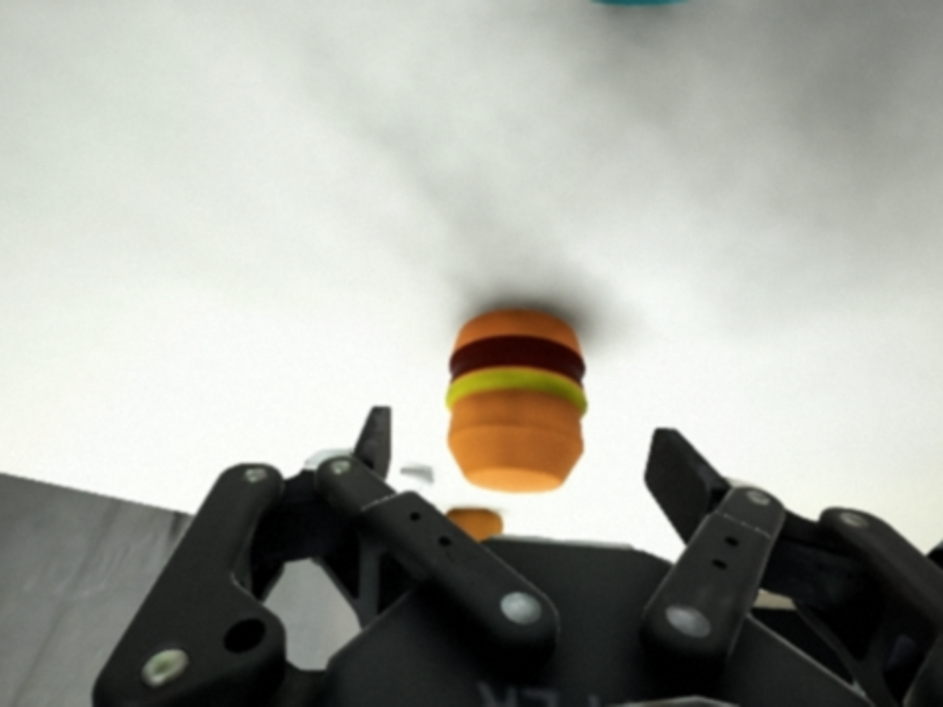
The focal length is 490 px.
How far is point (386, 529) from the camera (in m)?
0.091
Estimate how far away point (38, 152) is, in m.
0.135
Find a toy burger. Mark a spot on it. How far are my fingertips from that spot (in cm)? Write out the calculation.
Where the fingertips would meet: pixel (516, 426), depth ≈ 17.6 cm
Toy burger: pixel (492, 364), depth ≈ 16.9 cm
Ahead = object depth − fingertip depth = 16.9 − 17.6 = -0.7 cm
Right of the fingertips ≈ -0.9 cm
Down from the fingertips ≈ -2.2 cm
Total distance = √(ahead² + right² + down²) = √((-0.7)² + (-0.9)² + (-2.2)²) = 2.5 cm
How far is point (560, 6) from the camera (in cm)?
9.1
